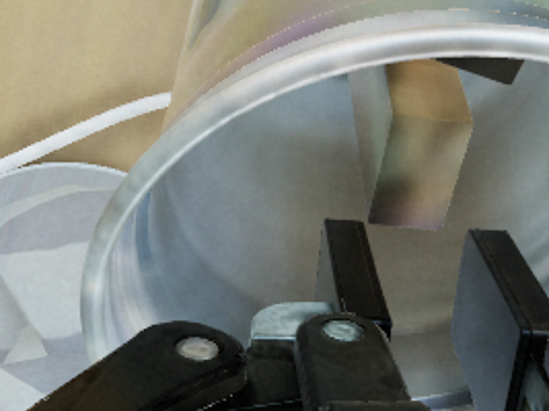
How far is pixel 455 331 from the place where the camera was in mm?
170

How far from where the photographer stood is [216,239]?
18.7cm

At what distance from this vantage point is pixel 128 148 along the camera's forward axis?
26.8cm

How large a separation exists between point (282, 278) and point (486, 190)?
0.049 metres

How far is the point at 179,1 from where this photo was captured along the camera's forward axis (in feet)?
0.788

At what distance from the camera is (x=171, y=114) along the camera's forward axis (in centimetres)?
14.7

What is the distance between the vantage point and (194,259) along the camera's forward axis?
0.177m

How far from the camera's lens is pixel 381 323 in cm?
13.1

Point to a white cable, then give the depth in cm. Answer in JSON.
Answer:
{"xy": [75, 136], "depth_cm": 25.3}

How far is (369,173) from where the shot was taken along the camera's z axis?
18.5cm

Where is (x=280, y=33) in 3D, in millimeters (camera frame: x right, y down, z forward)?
(1, -22, 127)

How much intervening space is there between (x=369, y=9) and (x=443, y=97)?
0.177 ft

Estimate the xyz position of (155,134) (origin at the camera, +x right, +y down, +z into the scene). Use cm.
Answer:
(-3.2, -1.9, 26.5)
